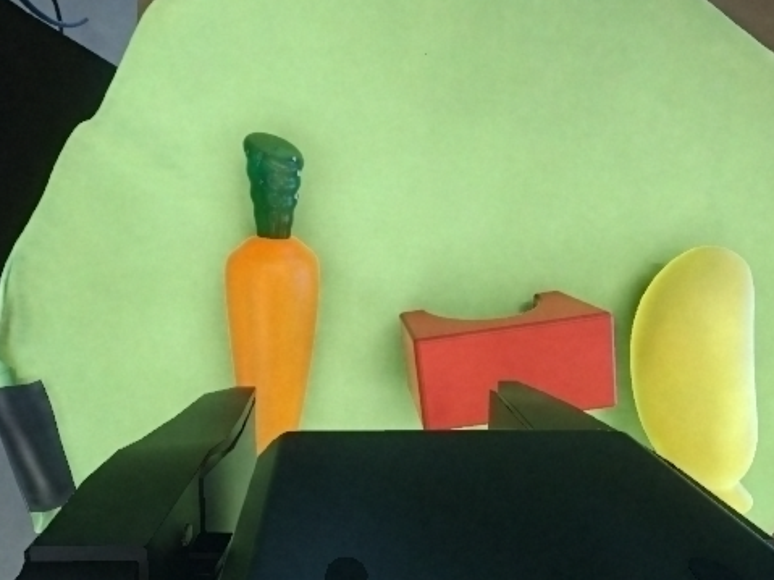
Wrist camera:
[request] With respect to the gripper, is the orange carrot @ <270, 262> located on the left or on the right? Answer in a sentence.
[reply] The lateral correction needed for the orange carrot @ <270, 262> is to the left.
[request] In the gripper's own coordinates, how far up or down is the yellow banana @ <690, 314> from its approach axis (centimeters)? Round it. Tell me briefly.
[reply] It's 2 cm up.
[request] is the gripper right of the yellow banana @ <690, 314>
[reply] no
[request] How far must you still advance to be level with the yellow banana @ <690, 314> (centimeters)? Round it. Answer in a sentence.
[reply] The yellow banana @ <690, 314> lies ahead of the gripper tips, along the gripper axis, by 3 cm.
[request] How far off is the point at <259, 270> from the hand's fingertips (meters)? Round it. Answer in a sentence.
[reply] The gap between the jaw tips and the point at <259, 270> is about 0.05 m.
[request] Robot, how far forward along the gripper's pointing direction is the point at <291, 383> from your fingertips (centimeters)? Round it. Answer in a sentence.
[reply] The approach depth from the fingertips to the point at <291, 383> is about 3 cm.
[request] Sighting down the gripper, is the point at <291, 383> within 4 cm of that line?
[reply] yes
